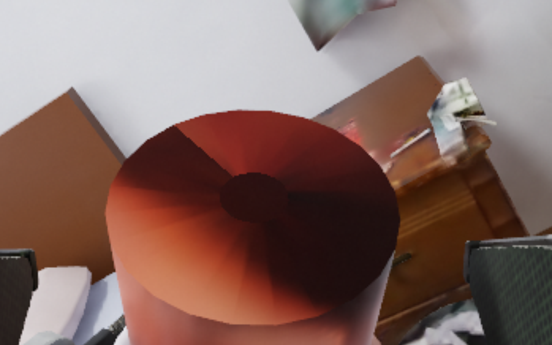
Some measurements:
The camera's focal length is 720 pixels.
Q1. Find the depth of the point at [269, 27]. Round it. Write numbers in words.
A1. one hundred sixty centimetres

Q2. What distance is there between the point at [340, 83] and the point at [10, 219]? Round it. Write numbers in words.
A2. eighty-four centimetres

Q3. between the point at [173, 51] and the point at [445, 163] which is further from camera
A3. the point at [173, 51]

Q4. Can you measure the point at [445, 163] to the point at [100, 90]? Round it. Write numbers in words.
A4. eighty-nine centimetres

Q5. How far apart, point to point, are the point at [173, 51] and the point at [478, 51]? Round it. Write numbers in words.
A5. sixty-eight centimetres

